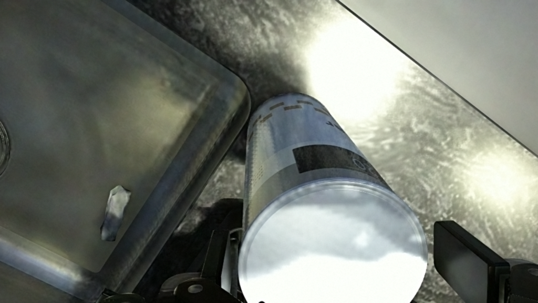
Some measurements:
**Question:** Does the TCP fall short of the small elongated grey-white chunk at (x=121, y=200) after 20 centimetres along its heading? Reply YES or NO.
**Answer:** YES

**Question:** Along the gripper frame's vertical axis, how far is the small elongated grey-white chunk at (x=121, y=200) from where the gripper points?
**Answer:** The gripper should go 9.0 centimetres down.

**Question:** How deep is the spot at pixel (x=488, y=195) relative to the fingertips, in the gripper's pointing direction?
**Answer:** 16.7 centimetres or so.

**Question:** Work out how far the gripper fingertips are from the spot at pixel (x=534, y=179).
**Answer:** The spot at pixel (x=534, y=179) is 27.8 centimetres away.

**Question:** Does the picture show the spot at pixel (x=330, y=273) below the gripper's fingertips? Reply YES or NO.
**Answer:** YES.

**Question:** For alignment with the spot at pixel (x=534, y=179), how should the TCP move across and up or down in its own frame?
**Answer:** The gripper should go 22.2 centimetres to the right and 2.4 centimetres down.

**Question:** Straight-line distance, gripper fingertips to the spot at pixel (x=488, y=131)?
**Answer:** approx 23.3 centimetres

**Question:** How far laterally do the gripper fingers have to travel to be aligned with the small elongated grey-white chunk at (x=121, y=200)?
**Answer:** 20.2 centimetres to the left, approximately.

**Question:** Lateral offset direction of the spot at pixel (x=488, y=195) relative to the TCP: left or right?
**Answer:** Right!

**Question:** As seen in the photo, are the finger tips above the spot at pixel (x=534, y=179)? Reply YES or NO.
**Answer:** NO.

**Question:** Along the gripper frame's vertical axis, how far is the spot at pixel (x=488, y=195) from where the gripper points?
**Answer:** For the arm to point straight at the spot at pixel (x=488, y=195), its up/down shift in the tool frame is 4.0 centimetres down.

